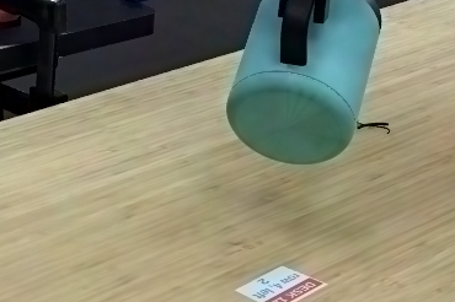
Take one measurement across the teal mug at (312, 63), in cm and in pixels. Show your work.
Real size ≈ 8.8 cm
Endpoints: (247, 42), (367, 82)
Size in the image = √((367 - 247)² + (82 - 42)²) = 126 px
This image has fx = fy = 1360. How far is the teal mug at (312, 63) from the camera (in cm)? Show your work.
Depth = focal length · real size / size in the image = 1360 · 8.8 / 126 = 95.0 cm
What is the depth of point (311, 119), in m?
0.927
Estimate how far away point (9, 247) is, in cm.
94.5
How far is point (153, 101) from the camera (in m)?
1.214
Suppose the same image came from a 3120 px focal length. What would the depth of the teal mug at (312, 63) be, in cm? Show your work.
Depth = focal length · real size / size in the image = 3120 · 8.8 / 126 = 217.9 cm
